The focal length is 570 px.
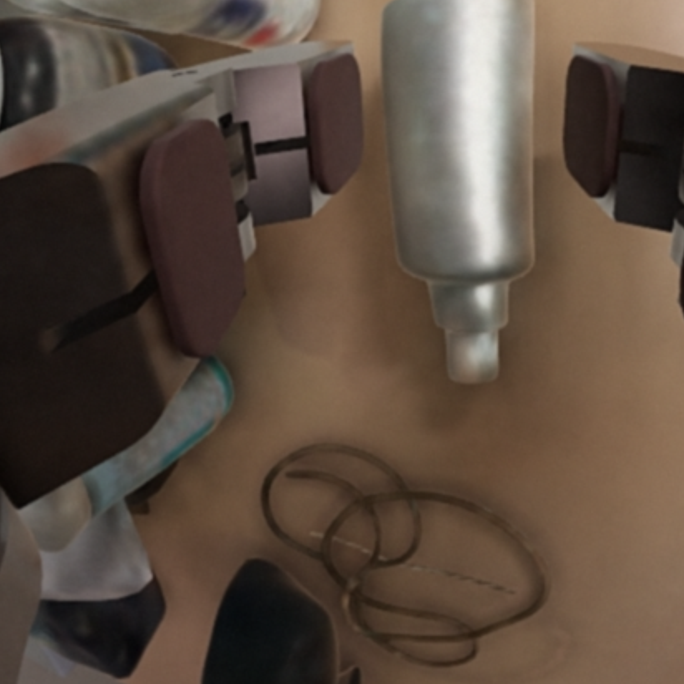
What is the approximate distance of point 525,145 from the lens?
14.7cm

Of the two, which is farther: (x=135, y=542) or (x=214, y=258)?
(x=135, y=542)

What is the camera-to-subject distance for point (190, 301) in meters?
0.069

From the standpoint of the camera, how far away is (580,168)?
4.57 inches

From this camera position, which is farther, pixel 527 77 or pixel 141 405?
pixel 527 77

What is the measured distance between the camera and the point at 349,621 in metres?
0.269

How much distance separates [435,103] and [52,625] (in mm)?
332

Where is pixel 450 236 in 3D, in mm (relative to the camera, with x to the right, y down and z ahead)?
(29, -28, 148)

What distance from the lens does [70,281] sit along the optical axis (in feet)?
0.179

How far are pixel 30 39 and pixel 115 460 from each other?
0.454 ft

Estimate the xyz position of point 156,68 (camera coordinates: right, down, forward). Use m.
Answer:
(-0.074, -0.101, 0.192)

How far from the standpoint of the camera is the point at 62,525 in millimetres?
158

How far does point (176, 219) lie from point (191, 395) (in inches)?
6.64

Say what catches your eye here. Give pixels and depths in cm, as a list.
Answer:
- silver canister (459, 156): 14.3 cm

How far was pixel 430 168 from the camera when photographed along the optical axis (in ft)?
0.478

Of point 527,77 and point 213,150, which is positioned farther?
point 527,77

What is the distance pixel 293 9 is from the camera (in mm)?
166

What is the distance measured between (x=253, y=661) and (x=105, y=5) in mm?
249
